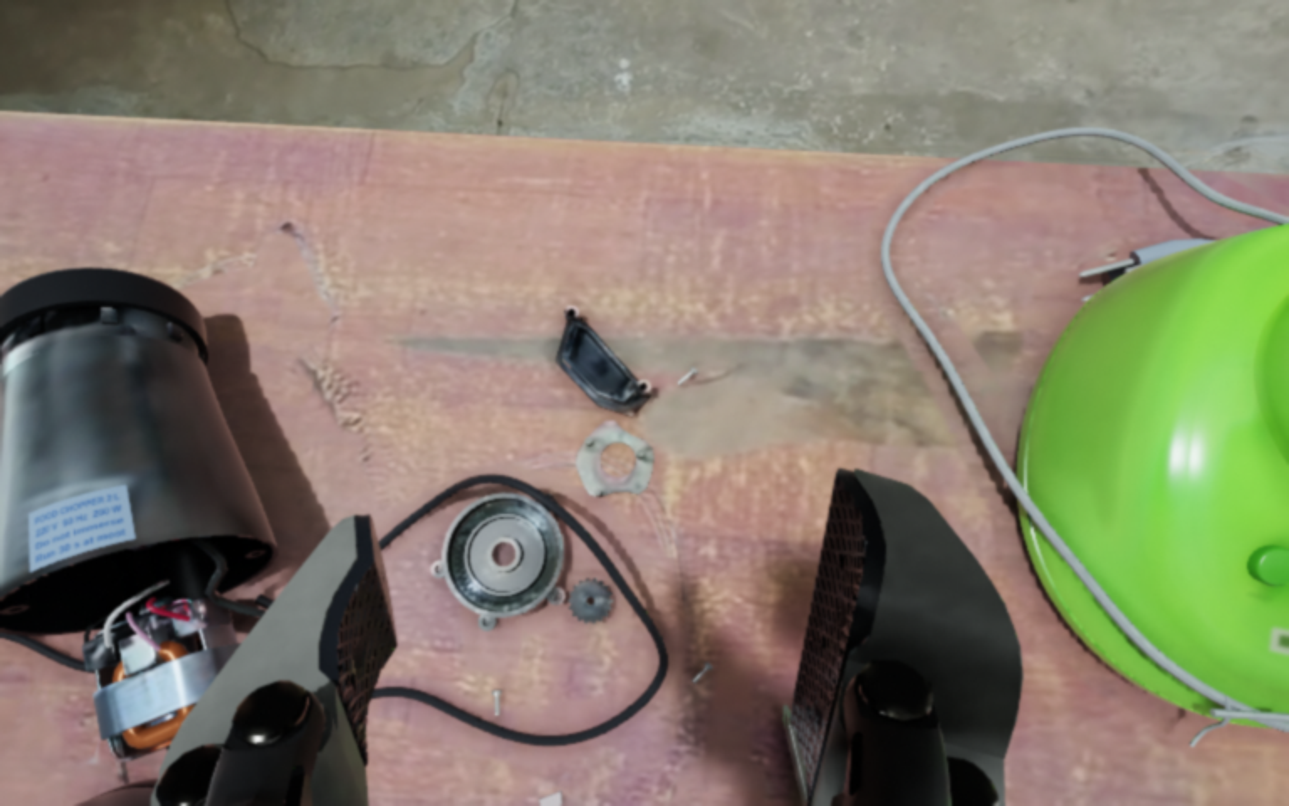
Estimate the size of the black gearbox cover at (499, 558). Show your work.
Physical size ≈ 5.8 cm
Opposite edges: (446, 579), (562, 535)
Size in the image = √((562 − 446)² + (579 − 535)²) = 124 px
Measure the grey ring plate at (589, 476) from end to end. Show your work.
Physical size ≈ 3.9 cm
Opposite edges: (576, 458), (654, 458)
Size in the image = 654 − 576 = 78 px
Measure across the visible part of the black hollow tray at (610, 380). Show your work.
Physical size ≈ 5.7 cm
Opposite edges: (564, 333), (639, 410)
Size in the image = √((639 − 564)² + (410 − 333)²) = 107 px
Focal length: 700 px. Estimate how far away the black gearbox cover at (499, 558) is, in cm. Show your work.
Distance = focal length × physical size / size in the image = 700 × 5.8 / 124 = 32.7 cm
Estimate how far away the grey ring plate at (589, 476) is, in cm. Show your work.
Distance = focal length × physical size / size in the image = 700 × 3.9 / 78 = 35.0 cm
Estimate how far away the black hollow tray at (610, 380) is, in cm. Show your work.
Distance = focal length × physical size / size in the image = 700 × 5.7 / 107 = 37.3 cm
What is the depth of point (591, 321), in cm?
37.2
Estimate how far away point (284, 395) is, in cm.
36.3
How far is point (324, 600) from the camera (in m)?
0.105
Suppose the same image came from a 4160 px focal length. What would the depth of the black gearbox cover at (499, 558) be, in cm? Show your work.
Distance = focal length × physical size / size in the image = 4160 × 5.8 / 124 = 194.6 cm
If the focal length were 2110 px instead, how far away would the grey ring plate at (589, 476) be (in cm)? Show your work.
Distance = focal length × physical size / size in the image = 2110 × 3.9 / 78 = 105.5 cm
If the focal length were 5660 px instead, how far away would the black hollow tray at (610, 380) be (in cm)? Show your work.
Distance = focal length × physical size / size in the image = 5660 × 5.7 / 107 = 301.5 cm
